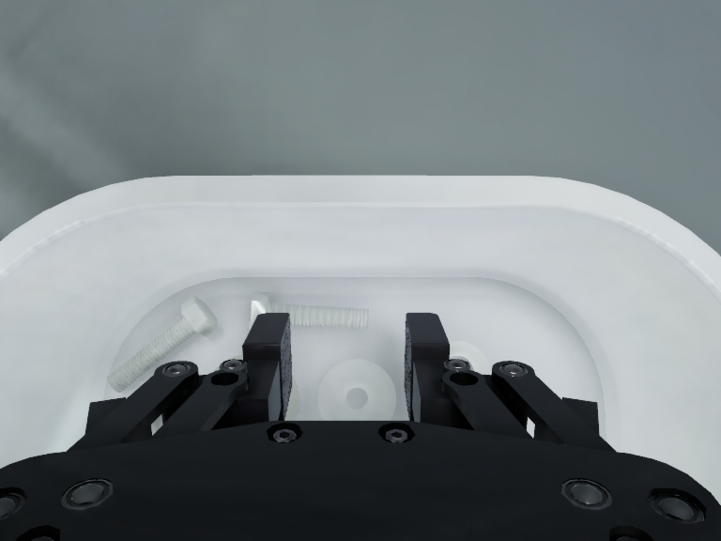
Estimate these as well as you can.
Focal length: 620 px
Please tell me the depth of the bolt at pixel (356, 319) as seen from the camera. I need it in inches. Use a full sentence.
The bolt at pixel (356, 319) is at a depth of 6.6 in.

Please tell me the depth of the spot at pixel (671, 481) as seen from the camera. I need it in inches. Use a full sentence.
The spot at pixel (671, 481) is at a depth of 3.0 in.

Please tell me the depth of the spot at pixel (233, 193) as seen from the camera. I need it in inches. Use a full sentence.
The spot at pixel (233, 193) is at a depth of 4.5 in.

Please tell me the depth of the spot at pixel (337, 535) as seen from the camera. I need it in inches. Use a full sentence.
The spot at pixel (337, 535) is at a depth of 2.7 in.

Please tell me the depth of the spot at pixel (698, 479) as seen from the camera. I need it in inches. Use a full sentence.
The spot at pixel (698, 479) is at a depth of 5.2 in.

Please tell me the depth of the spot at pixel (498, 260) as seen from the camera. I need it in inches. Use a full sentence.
The spot at pixel (498, 260) is at a depth of 6.3 in.

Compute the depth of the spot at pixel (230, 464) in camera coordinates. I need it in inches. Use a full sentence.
The camera sees the spot at pixel (230, 464) at a depth of 3.2 in.

